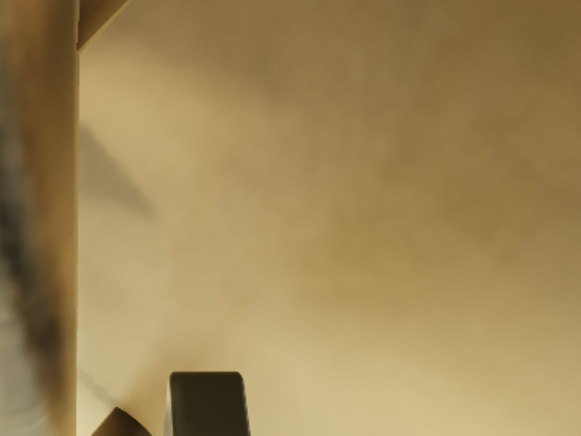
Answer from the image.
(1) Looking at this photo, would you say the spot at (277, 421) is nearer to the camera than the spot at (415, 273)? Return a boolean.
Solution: False
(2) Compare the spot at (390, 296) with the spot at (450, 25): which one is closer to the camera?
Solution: The spot at (450, 25).
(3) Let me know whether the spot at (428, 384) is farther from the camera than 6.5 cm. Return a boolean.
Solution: True
